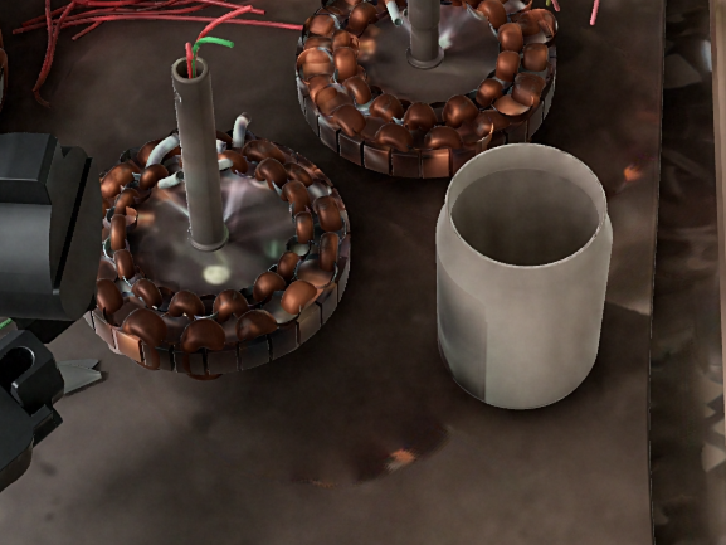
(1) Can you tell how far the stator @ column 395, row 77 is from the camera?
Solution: Approximately 81.7 centimeters
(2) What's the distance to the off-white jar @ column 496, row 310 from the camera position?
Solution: Approximately 67.2 centimeters
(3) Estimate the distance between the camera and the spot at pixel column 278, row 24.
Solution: Approximately 89.0 centimeters
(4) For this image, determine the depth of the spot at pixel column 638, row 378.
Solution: Approximately 74.6 centimeters
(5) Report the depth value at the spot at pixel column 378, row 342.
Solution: Approximately 76.5 centimeters
